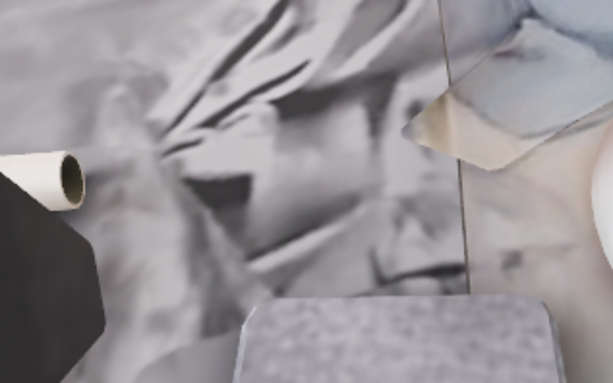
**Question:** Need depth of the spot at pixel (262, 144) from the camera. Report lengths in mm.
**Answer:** 175 mm

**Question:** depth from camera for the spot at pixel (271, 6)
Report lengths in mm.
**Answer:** 216 mm

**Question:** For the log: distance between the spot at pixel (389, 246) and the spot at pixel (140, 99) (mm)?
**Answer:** 84 mm

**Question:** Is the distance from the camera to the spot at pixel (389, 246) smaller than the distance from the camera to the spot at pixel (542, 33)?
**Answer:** yes

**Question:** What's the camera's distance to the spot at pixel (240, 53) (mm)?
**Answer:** 202 mm

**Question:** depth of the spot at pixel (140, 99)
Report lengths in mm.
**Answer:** 193 mm

